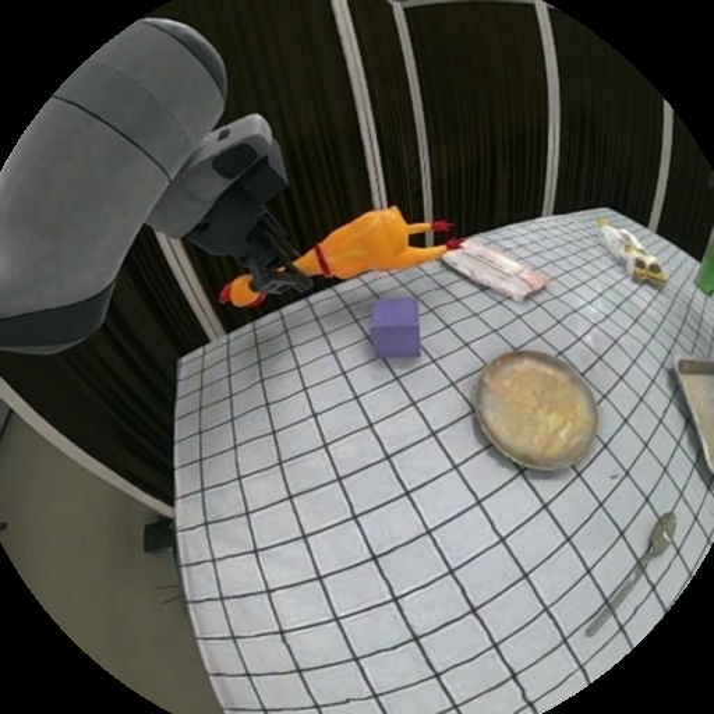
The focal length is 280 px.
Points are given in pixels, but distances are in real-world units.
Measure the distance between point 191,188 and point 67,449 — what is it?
492 mm

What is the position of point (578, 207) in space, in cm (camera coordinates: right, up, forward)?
(84.2, 57.1, 70.6)

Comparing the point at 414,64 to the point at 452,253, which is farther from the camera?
the point at 414,64

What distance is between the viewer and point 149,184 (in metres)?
0.08

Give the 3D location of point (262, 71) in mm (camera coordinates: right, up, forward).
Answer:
(-180, 546, 304)

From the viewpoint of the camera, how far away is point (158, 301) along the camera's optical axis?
1.641 ft

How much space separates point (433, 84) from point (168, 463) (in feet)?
4.65

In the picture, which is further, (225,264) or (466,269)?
(225,264)

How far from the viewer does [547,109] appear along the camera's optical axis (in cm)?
49.2

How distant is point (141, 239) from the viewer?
1.399 ft

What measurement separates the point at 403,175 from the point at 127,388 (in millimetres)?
904

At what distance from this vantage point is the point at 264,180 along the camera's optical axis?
0.537ft

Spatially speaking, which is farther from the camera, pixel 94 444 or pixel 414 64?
pixel 414 64

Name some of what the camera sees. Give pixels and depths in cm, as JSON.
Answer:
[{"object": "purple cube", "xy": [403, 340], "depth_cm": 28.5}, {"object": "orange rubber chicken", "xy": [356, 255], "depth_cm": 30.1}]

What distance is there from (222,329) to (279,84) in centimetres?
63.8

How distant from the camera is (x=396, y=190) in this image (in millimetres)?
669

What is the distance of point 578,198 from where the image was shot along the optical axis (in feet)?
2.24

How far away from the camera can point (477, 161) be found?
2.534ft
